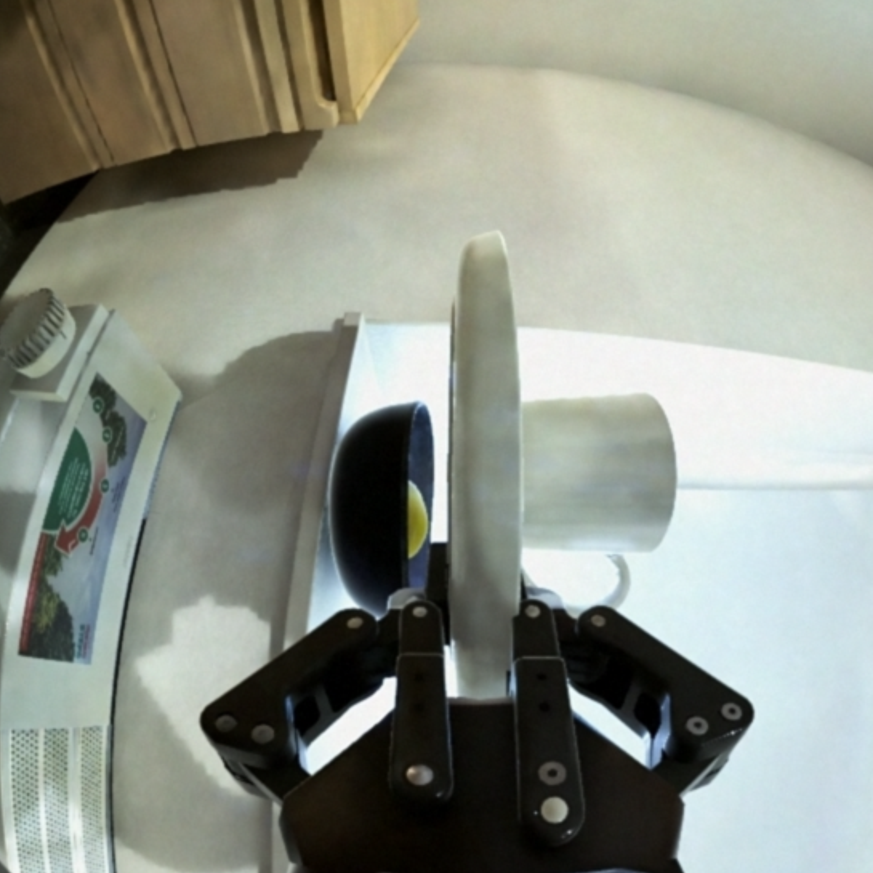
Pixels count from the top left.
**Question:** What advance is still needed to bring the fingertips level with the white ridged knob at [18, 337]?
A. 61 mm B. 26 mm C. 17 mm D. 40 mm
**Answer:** A

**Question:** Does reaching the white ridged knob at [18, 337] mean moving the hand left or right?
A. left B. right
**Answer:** A

